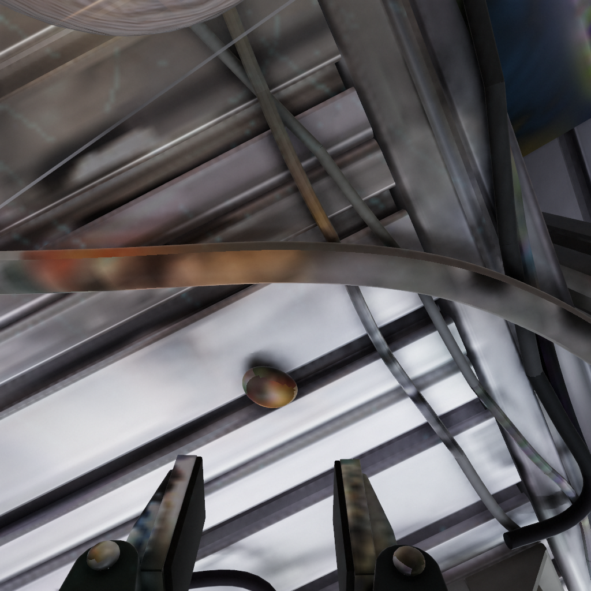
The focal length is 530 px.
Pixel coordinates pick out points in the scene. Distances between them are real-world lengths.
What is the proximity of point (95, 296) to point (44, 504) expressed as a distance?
0.087 metres

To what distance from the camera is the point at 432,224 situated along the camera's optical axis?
16.7 cm

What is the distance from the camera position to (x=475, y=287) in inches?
6.15

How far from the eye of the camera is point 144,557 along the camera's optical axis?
105 mm

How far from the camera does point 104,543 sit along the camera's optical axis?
0.097 metres

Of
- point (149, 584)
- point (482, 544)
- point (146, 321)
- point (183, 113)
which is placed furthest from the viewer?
point (482, 544)

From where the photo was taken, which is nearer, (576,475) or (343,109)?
(343,109)

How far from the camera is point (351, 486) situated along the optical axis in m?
0.127

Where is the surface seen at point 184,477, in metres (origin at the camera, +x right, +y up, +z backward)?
(-0.027, -0.044, -0.128)

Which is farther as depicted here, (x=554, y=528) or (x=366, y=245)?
(x=554, y=528)

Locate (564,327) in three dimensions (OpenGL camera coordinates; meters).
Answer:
(0.081, -0.010, -0.161)

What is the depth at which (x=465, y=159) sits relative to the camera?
17.4 centimetres

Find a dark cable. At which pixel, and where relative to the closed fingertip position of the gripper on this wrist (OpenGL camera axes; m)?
(210, 581), offset (-0.022, -0.048, -0.041)

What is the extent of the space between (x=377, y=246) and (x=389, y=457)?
3.22 inches

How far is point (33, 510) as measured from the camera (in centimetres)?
19.5

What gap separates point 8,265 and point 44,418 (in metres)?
0.055

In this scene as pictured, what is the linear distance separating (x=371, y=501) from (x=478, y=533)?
10.1 cm

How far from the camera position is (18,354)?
0.545 ft
